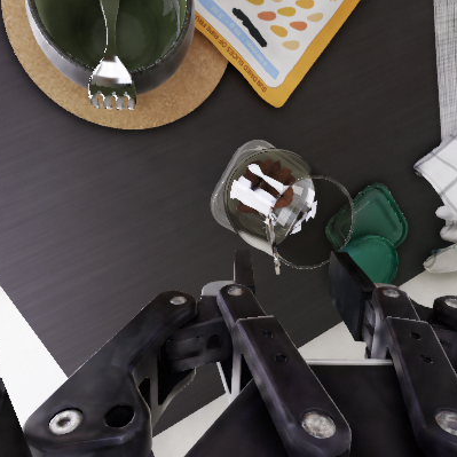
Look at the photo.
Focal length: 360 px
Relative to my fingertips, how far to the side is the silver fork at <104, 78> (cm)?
9.5 cm left
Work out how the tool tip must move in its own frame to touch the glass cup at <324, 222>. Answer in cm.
5.6 cm right; 2.5 cm down; 14.0 cm forward
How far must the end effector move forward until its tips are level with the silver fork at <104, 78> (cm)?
5.0 cm
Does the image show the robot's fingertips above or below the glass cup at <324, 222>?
below
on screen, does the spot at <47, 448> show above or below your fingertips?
below
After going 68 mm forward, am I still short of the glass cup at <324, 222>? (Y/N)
Y
